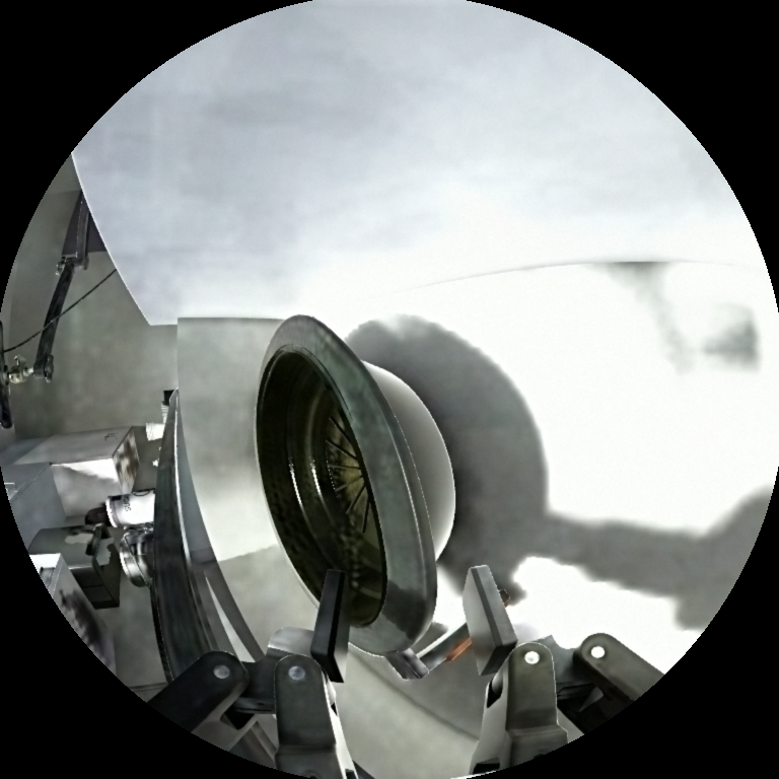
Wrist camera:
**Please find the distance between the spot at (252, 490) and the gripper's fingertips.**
around 188 millimeters

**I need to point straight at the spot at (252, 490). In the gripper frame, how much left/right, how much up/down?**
132 millimeters to the left / 40 millimeters down

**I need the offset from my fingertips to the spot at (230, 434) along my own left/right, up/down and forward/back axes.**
141 millimeters to the left / 16 millimeters up / 121 millimeters forward

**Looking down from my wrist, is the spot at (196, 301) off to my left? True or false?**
true

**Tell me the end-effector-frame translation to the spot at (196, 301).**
123 millimeters to the left / 116 millimeters up / 63 millimeters forward

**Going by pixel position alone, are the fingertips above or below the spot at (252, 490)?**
below

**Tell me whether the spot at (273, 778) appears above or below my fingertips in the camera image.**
below

